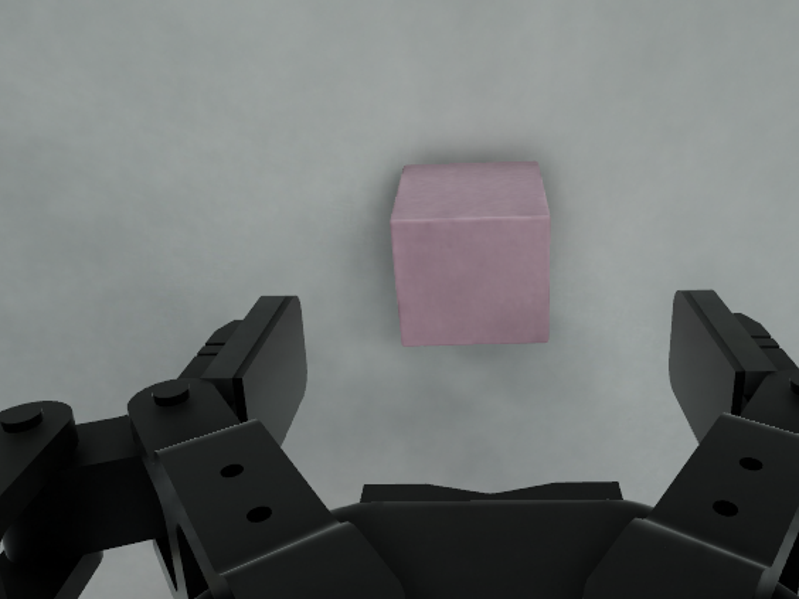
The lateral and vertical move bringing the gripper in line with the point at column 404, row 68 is 20 mm to the left and 49 mm up.
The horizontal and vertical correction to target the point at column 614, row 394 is 40 mm to the right and 50 mm down.
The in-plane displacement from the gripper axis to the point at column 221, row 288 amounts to 74 mm to the left and 12 mm down.
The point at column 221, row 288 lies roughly 93 mm from the fingertips.
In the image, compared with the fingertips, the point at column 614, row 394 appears lower.
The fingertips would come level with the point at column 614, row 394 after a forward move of 61 mm.
